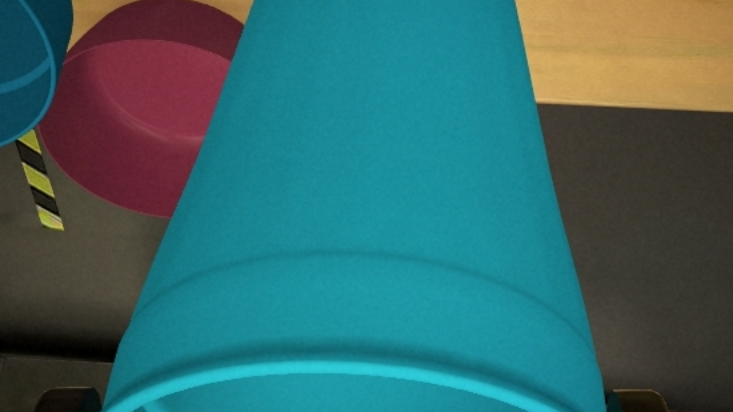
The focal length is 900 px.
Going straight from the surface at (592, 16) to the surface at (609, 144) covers 1.51 m.
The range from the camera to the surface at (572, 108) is 1.82 m.
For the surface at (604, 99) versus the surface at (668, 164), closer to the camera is the surface at (604, 99).
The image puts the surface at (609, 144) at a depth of 1.90 m.
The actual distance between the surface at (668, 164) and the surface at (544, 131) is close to 0.30 m.
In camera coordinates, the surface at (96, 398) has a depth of 0.12 m.
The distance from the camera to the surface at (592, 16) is 0.44 m.
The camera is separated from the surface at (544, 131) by 1.87 m.
